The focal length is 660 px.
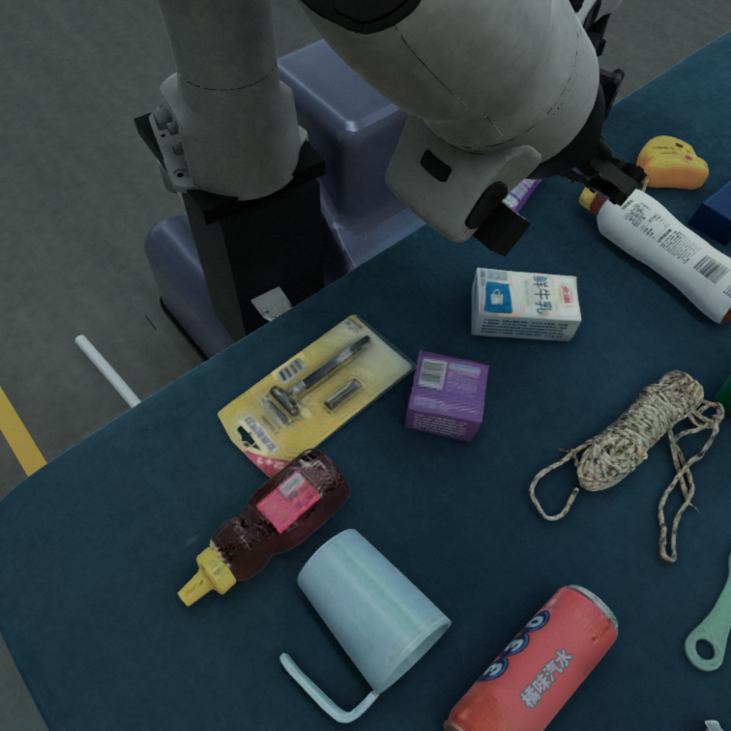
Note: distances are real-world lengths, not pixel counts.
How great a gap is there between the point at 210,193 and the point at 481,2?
60.9 centimetres

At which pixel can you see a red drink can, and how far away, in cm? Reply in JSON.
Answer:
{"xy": [543, 688], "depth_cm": 48.5}

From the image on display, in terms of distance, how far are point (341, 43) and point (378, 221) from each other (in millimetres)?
774

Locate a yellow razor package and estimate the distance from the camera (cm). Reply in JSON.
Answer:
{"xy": [350, 361], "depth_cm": 69.2}

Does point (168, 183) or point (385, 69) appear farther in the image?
point (168, 183)

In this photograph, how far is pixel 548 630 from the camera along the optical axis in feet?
1.67

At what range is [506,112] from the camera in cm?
31.0

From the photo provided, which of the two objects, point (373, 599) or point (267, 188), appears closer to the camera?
point (373, 599)

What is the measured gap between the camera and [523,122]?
318 mm

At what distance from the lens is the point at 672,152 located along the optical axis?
83.3 centimetres

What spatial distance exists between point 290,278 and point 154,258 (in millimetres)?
434

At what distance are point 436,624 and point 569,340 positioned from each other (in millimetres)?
354

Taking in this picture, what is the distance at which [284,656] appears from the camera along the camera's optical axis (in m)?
0.52

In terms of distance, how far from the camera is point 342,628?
1.643 ft

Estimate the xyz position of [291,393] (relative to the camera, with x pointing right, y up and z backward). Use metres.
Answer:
(-0.074, -0.027, -0.655)

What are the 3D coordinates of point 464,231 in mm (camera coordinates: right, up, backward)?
(57, 77, -377)

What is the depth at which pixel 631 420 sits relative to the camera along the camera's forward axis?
628 mm

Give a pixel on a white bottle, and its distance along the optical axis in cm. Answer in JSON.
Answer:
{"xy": [640, 218], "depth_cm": 74.1}

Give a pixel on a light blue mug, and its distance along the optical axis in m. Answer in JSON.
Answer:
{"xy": [358, 589], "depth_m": 0.504}

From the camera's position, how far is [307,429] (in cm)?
64.7

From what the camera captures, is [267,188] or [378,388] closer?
[378,388]

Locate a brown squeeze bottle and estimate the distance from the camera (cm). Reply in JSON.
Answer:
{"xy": [307, 505], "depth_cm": 55.7}

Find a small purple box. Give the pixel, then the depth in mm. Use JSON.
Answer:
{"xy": [443, 407], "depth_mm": 618}
